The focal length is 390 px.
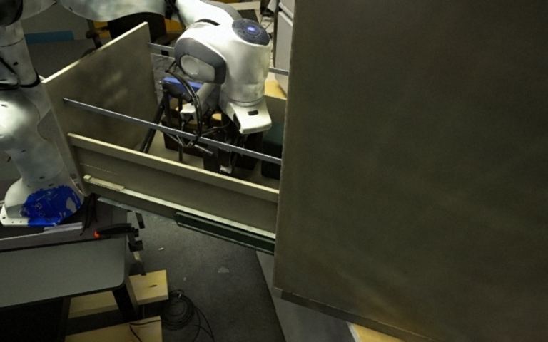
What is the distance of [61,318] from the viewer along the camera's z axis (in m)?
1.561

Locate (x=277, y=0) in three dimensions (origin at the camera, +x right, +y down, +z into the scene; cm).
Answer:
(1.6, -84.9, 195.3)

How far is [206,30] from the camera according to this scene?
704 millimetres

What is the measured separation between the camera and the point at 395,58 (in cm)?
48.3

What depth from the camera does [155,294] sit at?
175.0 centimetres

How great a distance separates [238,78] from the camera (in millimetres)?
717

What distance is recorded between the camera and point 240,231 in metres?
0.823

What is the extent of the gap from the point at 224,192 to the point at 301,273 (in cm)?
23.4

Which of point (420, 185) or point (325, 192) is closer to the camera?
point (420, 185)

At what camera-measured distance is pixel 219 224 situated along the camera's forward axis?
0.835 m

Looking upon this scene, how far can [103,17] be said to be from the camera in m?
0.732

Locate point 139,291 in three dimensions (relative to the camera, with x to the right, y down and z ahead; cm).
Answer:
(-60.2, 53.8, 175.9)

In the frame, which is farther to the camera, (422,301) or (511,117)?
(422,301)

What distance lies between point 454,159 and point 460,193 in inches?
2.39

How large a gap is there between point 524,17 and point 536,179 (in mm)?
218

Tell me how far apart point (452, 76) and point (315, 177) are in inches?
10.10

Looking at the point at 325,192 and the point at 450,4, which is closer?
the point at 450,4
